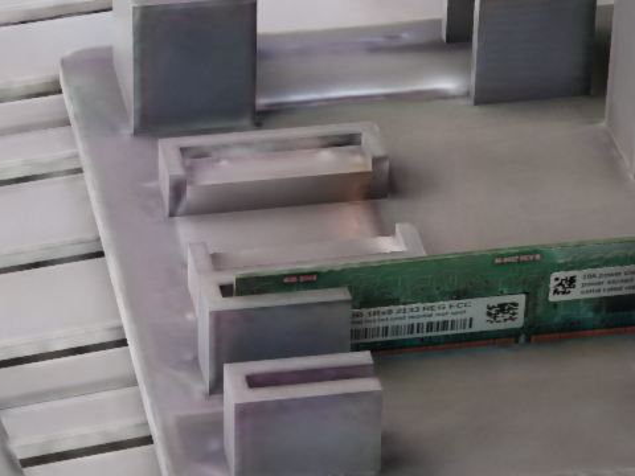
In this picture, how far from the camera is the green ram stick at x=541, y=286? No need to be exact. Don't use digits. Eighty-three centimetres
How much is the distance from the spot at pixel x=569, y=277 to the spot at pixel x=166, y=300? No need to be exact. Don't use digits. Ten centimetres
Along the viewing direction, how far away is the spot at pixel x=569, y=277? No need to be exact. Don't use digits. Eighty-three centimetres
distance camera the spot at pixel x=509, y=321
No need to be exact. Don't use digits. Eighty-four centimetres
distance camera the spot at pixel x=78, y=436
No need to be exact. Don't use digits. Eighty-two centimetres
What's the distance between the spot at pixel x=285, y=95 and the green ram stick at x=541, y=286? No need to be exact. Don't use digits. Thirteen centimetres
